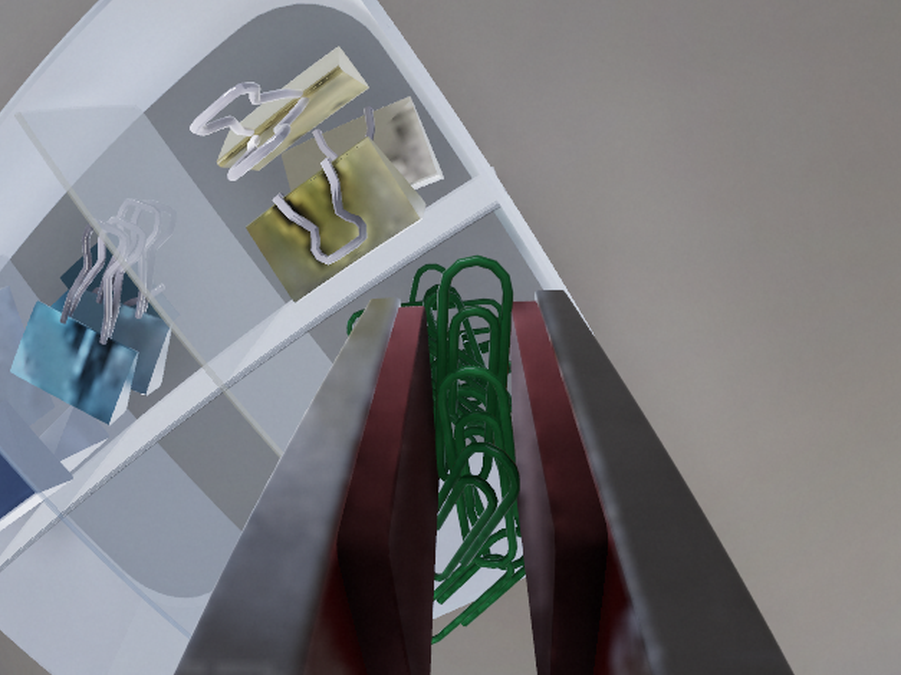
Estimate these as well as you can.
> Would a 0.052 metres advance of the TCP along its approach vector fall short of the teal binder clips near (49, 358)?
no
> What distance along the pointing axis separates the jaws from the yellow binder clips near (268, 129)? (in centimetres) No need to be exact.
The yellow binder clips near (268, 129): 3 centimetres.
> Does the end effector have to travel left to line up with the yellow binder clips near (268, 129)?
yes
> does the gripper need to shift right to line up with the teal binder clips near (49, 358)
no
